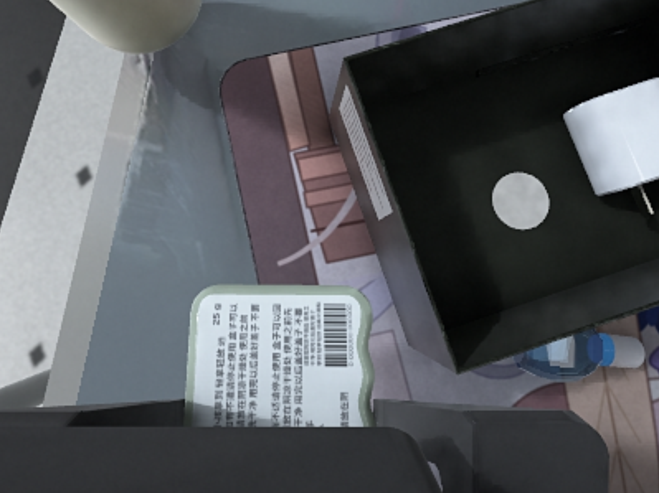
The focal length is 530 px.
Question: For this image, determine the depth of the white charger plug at pixel <643, 112>.
Answer: 23.7 cm

Question: Compute the depth of the point at <501, 38> in camera coordinates.
Answer: 22.1 cm

Question: closer one? the point at <114, 434> / the point at <658, 225>
Answer: the point at <114, 434>

Question: How far does the point at <304, 373> lie from the point of view of this shot?
Answer: 15.0 cm

Question: Does the point at <410, 145> appear deeper in the image than the point at <417, 299>?
Answer: yes

Question: Work out how far the point at <592, 43> is from the camera's viewpoint.
Answer: 26.8 cm

Question: Any idea how far the point at <501, 38> is from the white charger plug at pixel <643, 112>?
Answer: 7.2 cm

